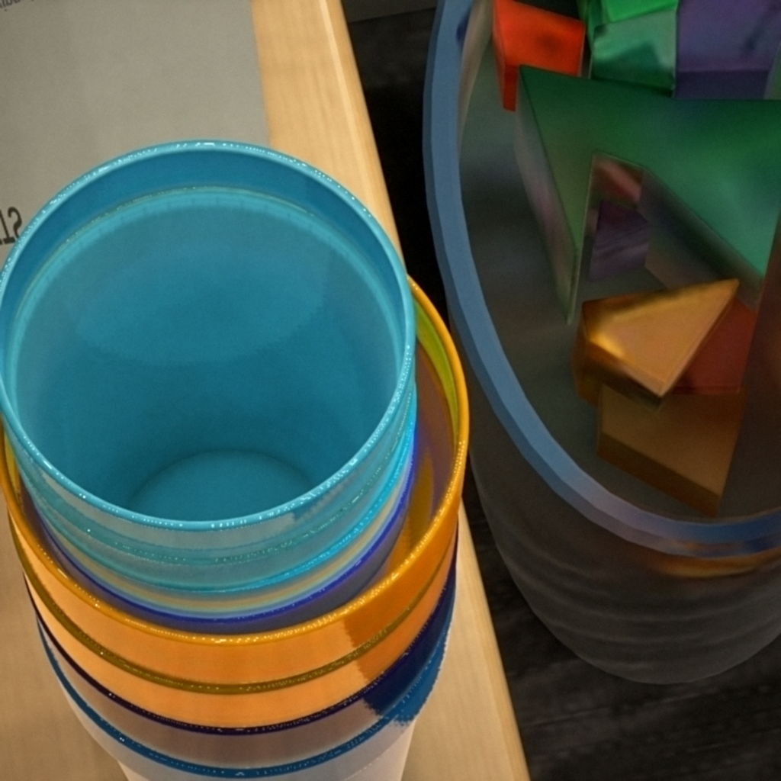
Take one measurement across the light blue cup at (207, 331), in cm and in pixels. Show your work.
Real size ≈ 7.5 cm
Endpoints: (207, 140), (207, 558)
Size in pixels = 558 - 140 = 418 px
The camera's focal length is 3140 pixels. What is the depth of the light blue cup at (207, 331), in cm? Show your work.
Depth = focal length × real size / size in pixels = 3140 × 7.5 / 418 = 56.3 cm
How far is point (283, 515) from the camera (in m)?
0.53
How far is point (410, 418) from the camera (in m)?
0.57
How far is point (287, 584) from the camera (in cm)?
56.0
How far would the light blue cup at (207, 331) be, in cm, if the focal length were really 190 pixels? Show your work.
Depth = focal length × real size / size in pixels = 190 × 7.5 / 418 = 3.4 cm
